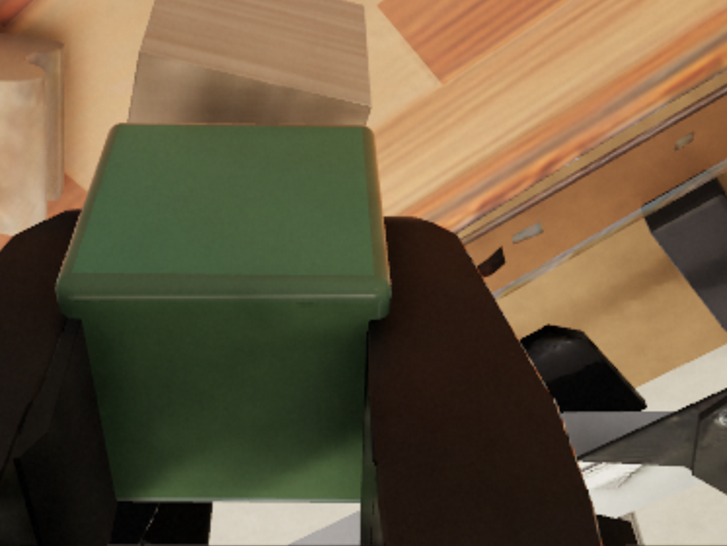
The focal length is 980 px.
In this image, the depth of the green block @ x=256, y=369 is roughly 8.8 cm.
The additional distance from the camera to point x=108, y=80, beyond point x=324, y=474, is 18.0 cm.
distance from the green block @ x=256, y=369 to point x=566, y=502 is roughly 3.2 cm
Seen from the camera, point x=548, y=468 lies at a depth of 7.0 cm.
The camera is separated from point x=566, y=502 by 6.8 cm.
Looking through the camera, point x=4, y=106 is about 24.8 cm away.
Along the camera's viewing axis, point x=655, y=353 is 88.0 cm out.
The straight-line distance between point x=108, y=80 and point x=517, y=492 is 23.6 cm.
